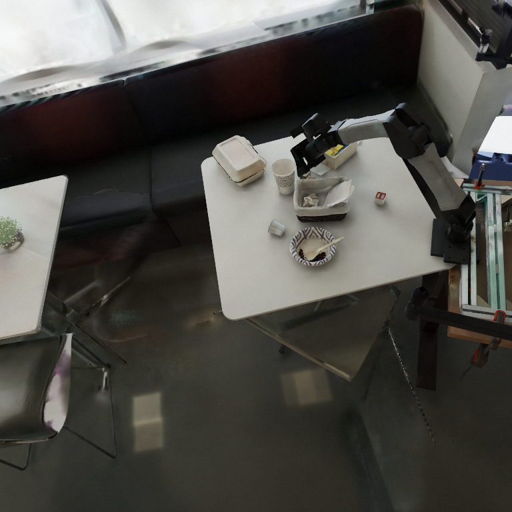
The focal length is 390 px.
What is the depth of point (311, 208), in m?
1.309
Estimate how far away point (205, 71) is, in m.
1.905
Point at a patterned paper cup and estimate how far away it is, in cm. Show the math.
Position in the image: (283, 178)
Edges: (283, 158), (283, 194)
Apparent size = 194 - 158 = 36 px
Actual size ~ 13.1 cm
Distance from the camera = focal length * actual size / apparent size = 390 * 13.1 / 36 = 141.9 cm
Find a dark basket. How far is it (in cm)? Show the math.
Position in the image: (319, 219)
Edges: (298, 219), (345, 216)
Apparent size = sqrt((345 - 298)**2 + (219 - 216)**2) = 47 px
Actual size ~ 16.3 cm
Distance from the camera = focal length * actual size / apparent size = 390 * 16.3 / 47 = 135.3 cm
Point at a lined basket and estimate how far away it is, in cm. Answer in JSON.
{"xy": [324, 189], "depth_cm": 141.6}
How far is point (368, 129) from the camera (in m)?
1.123
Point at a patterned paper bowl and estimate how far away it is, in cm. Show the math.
Position in the image: (304, 239)
Edges: (292, 239), (334, 253)
Apparent size = sqrt((334 - 292)**2 + (253 - 239)**2) = 44 px
Actual size ~ 15.1 cm
Distance from the camera = focal length * actual size / apparent size = 390 * 15.1 / 44 = 133.8 cm
